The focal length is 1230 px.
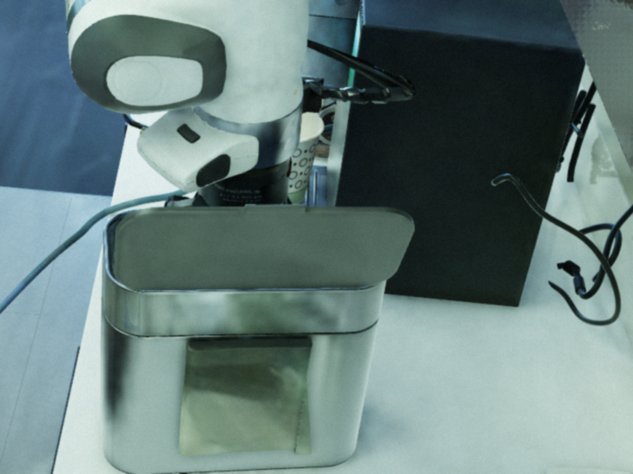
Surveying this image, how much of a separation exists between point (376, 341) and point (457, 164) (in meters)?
0.209

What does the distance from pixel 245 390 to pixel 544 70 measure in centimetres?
44.3

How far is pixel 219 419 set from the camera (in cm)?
109.0

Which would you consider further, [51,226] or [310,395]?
[51,226]

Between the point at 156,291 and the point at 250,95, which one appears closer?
the point at 250,95

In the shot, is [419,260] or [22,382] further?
[22,382]

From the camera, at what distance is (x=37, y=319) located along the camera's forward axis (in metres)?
2.597

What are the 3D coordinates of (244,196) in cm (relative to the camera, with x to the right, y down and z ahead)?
(-5.8, -3.3, 99.1)

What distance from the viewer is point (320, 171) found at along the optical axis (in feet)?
4.974

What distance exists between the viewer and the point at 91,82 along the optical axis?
88.0 centimetres

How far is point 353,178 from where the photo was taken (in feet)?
4.274

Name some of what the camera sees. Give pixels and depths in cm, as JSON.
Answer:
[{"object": "silver bin", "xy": [289, 305], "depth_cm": 103.7}]

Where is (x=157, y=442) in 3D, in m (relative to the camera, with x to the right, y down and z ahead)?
(-0.143, 0.185, 1.104)

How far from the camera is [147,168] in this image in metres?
1.548

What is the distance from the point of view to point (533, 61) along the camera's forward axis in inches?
48.10

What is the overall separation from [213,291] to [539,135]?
0.432 m

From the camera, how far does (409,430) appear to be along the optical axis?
121.7 centimetres

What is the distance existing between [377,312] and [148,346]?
0.655ft
